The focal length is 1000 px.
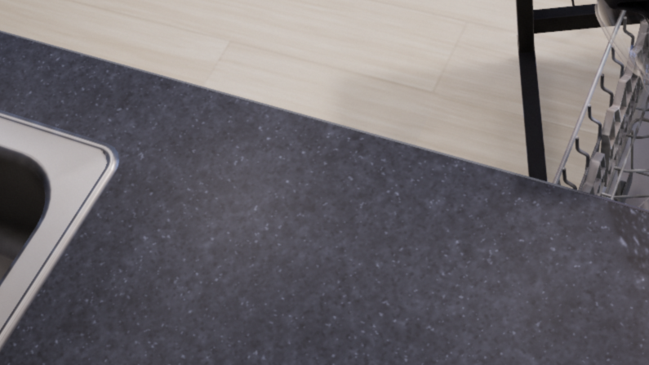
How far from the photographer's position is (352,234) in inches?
30.61

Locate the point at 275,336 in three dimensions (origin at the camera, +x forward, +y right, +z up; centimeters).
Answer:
(74.4, -3.6, -11.3)

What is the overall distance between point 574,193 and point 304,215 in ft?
0.688

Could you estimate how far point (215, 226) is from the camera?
0.806 m

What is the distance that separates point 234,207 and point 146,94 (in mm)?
155

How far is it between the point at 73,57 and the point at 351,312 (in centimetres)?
38.4

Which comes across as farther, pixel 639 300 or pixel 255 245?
pixel 255 245

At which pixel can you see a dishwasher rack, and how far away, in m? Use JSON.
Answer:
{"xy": [621, 119], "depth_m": 0.987}

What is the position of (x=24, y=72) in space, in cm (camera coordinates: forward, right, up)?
(94.0, -27.9, 10.3)

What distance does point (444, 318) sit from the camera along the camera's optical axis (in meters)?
0.725

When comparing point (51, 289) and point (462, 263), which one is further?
point (51, 289)

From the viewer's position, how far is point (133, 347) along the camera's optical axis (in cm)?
76.3

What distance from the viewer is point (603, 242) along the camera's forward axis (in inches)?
28.83

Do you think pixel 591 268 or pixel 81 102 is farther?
pixel 81 102

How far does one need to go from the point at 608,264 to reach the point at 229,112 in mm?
343

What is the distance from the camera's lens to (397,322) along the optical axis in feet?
2.396

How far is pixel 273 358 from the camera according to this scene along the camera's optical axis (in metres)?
0.735

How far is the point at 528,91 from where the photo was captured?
178.0cm
